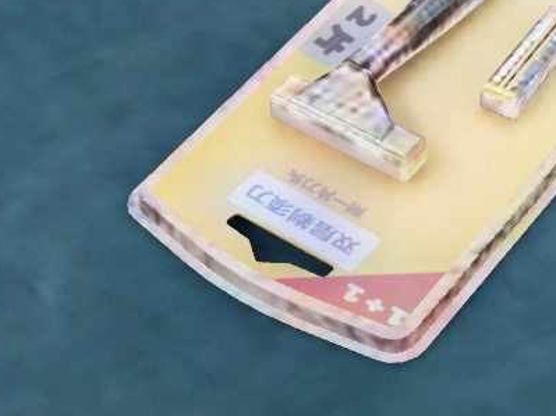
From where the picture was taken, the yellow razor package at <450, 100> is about 464 mm away.
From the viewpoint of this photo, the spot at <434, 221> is 434 mm away.
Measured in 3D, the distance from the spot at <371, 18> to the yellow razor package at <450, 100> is 43 mm.
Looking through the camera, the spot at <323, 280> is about 422 mm away.
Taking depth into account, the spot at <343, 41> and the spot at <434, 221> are 77 mm apart.
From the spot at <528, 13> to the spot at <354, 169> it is 84 mm.
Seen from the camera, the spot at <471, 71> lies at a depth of 472 mm.
